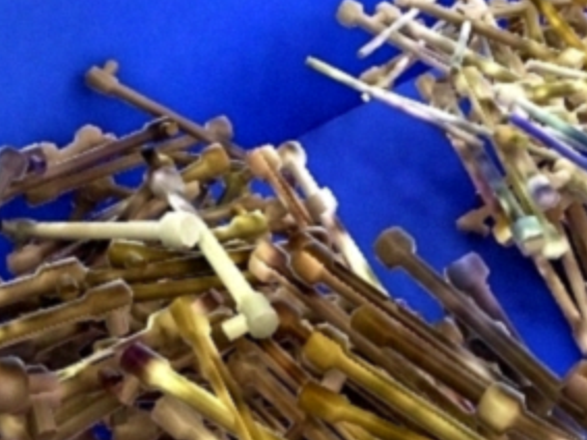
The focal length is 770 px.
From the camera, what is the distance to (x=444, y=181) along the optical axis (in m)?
0.386

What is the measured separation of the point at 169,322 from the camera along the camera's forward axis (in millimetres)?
190

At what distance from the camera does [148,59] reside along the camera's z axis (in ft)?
1.034

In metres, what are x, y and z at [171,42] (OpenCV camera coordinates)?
(-0.051, -0.073, 0.320)

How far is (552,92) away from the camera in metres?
0.274

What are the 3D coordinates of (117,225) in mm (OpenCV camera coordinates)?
(-54, 2, 230)

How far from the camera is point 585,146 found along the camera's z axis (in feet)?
0.842

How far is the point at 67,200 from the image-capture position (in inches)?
12.58

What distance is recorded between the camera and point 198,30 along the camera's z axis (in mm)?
327

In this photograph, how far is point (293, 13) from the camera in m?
0.362

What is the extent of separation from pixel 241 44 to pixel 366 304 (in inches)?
7.28

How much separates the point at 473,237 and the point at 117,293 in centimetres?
20.7

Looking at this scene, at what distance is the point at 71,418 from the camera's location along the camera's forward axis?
0.609ft

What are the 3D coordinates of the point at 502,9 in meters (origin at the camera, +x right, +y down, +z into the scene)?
(0.087, -0.088, 0.337)
